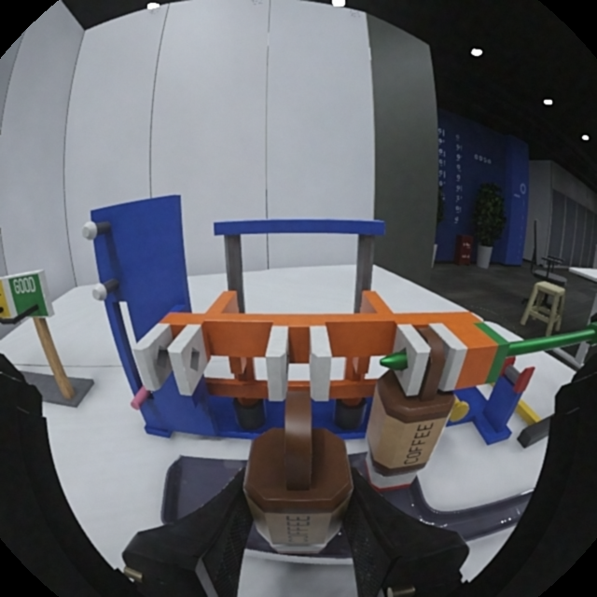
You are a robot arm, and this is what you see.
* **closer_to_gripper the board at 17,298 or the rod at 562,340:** rod
